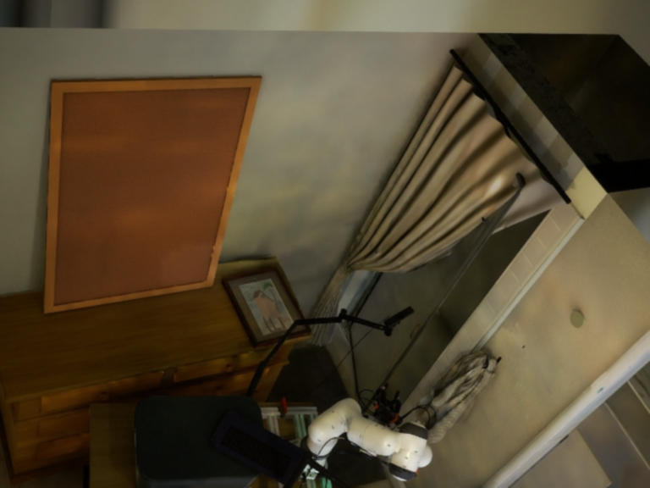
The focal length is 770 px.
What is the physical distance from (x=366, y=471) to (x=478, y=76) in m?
2.225

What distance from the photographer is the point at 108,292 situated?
333.0 centimetres

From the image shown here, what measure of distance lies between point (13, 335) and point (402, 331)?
5.879 feet

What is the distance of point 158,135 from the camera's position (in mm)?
2852

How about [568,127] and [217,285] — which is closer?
[568,127]

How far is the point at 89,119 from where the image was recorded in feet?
8.755

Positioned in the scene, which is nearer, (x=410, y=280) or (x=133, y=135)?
(x=133, y=135)

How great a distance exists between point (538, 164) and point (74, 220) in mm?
1781

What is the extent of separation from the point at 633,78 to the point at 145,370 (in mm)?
2577

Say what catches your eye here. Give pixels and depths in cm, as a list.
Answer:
- pinboard (149, 230): 317.4 cm
- chest drawer (49, 450): 347.7 cm
- keyboard (278, 464): 304.3 cm

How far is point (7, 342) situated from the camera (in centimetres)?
310.3

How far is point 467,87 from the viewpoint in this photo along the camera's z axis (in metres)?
3.129

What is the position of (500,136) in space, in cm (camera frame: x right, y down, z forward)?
(68.2, -41.6, 297.9)

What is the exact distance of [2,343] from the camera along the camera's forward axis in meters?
3.095

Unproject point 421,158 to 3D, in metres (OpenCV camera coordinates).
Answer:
(0.436, -0.387, 3.452)

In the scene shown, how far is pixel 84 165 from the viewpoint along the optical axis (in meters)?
2.798

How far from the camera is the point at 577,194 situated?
2837 mm

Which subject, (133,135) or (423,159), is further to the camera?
(423,159)
